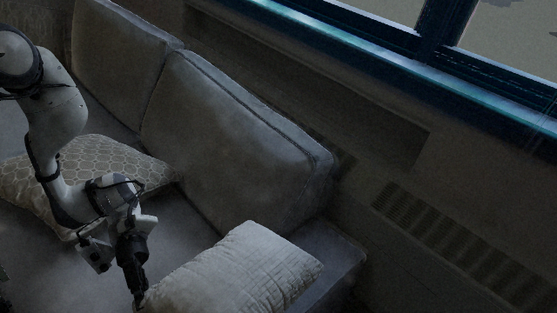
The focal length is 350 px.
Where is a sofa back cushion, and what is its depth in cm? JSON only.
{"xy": [134, 52], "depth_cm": 163.8}
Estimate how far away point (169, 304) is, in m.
0.75
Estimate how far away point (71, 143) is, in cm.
128.7
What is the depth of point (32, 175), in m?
1.11
